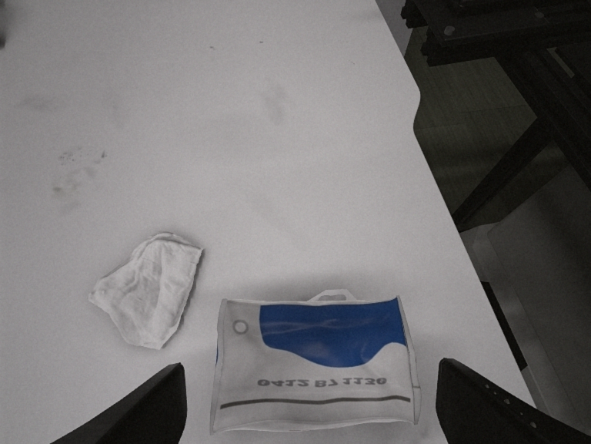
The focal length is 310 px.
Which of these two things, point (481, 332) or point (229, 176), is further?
point (229, 176)

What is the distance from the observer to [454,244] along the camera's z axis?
0.767ft

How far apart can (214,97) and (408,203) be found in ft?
0.677

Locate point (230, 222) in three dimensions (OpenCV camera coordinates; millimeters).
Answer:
(-51, 0, 243)

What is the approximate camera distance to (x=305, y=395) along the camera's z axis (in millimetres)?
95

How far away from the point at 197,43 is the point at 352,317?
0.345 metres

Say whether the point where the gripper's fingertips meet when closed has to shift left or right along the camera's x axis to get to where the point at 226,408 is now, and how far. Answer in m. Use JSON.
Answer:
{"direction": "left", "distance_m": 0.025}

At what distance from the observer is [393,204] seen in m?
0.249

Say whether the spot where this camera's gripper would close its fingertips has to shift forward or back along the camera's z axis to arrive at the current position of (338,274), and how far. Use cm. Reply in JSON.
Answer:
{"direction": "forward", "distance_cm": 11.6}

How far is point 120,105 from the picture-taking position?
297 millimetres

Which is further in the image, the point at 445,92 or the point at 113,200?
the point at 445,92

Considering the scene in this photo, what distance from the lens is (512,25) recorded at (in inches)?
12.39

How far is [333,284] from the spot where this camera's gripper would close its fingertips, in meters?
0.115

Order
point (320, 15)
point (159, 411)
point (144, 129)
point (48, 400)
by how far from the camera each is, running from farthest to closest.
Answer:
point (320, 15) > point (144, 129) > point (48, 400) > point (159, 411)

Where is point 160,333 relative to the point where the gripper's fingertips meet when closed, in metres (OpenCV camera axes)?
(-0.093, 0.016, 0.092)

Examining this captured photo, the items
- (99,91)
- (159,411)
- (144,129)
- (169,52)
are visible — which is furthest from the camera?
(169,52)

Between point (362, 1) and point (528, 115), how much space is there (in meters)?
1.272

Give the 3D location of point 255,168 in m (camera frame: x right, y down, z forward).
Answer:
(-0.035, -0.046, 0.264)

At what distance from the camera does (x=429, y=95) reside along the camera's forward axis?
132.0cm

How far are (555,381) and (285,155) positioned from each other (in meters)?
0.708

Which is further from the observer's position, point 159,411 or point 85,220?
point 85,220

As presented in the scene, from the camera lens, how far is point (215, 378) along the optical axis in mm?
98

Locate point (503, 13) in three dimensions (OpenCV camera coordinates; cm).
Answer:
(21.8, -21.8, 32.4)

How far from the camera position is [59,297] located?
0.715ft

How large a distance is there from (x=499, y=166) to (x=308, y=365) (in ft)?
2.145

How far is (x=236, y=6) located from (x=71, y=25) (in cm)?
18.6

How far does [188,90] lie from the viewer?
0.999 ft
